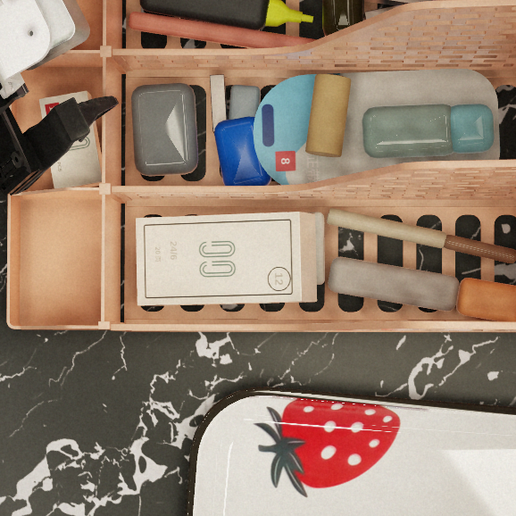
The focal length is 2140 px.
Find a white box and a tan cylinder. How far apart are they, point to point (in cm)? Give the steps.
White box: pixel (231, 259), depth ~ 127.1 cm
Tan cylinder: pixel (326, 124), depth ~ 127.5 cm
Offset across the image ~ 9.8 cm
Depth offset = 127.5 - 127.1 = 0.4 cm
Total distance = sqrt(offset across the image**2 + depth offset**2) = sqrt(9.8**2 + 0.4**2) = 9.8 cm
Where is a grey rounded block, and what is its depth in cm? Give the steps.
Location: (154, 127)
Edge pixels: (162, 83), (166, 174)
Size in pixels = sqrt((166 - 162)**2 + (174 - 83)**2) = 91 px
True size ~ 5.6 cm
Depth = focal length * true size / size in pixels = 2140 * 5.6 / 91 = 131.7 cm
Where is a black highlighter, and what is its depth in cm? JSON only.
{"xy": [231, 1], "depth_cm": 131.0}
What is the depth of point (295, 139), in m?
1.297
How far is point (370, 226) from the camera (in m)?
1.308
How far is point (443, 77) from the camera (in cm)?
129.9
